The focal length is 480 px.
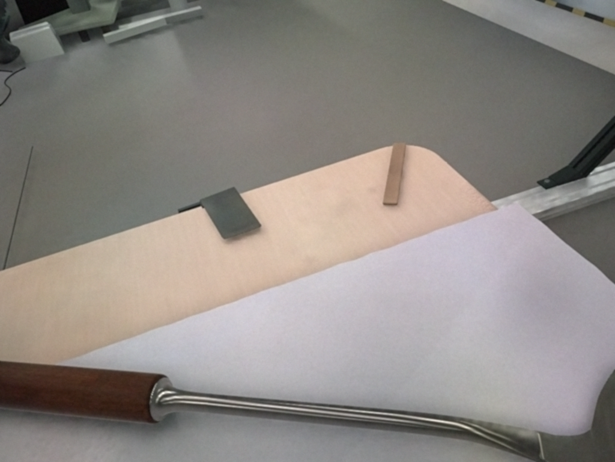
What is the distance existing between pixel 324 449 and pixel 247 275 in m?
0.110

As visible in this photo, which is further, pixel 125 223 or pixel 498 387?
pixel 125 223

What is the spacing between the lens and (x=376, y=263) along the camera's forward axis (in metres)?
0.213

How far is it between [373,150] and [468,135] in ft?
0.980

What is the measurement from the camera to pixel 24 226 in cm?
145.9

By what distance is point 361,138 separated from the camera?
5.141 ft

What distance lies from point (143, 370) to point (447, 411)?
11.5 cm

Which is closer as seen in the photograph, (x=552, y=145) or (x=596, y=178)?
(x=596, y=178)

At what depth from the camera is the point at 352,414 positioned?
0.466 feet

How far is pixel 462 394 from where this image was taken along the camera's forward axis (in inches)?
6.34

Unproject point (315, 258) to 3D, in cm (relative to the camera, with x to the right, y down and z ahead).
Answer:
(0.4, 1.4, 24.9)

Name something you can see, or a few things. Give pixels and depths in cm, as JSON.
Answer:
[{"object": "small brown stick", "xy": [394, 186], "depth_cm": 28.0}, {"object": "wooden-handled utensil", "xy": [114, 393], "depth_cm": 15.9}]

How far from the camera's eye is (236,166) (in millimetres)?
1547

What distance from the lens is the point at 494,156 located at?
1390 mm

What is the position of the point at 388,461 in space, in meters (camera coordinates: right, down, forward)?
(0.025, 0.072, 0.148)

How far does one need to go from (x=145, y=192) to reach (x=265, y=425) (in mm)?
1444

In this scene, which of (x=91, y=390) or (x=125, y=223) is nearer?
(x=91, y=390)

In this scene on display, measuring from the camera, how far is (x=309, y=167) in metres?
1.482
